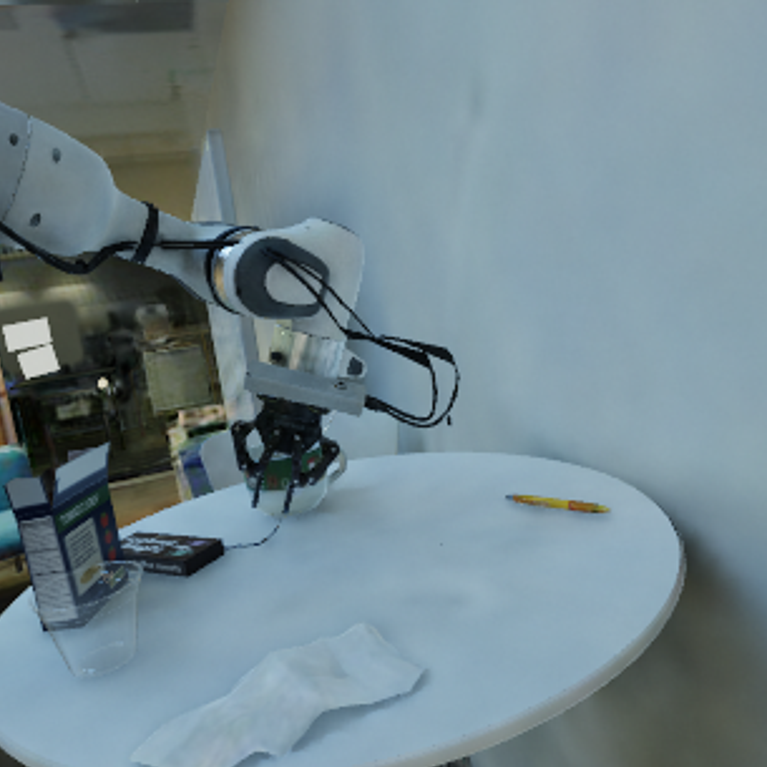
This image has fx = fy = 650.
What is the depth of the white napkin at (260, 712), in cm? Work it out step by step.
Actual size ≈ 18.6 cm
Edge pixels: (157, 766), (392, 644)
Apparent size = √((392 − 157)² + (766 − 644)²) = 265 px
Depth = focal length × actual size ÷ apparent size = 650 × 18.6 ÷ 265 = 45.6 cm
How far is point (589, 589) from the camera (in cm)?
58.6
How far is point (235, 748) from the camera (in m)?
0.429
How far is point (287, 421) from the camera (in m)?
0.792
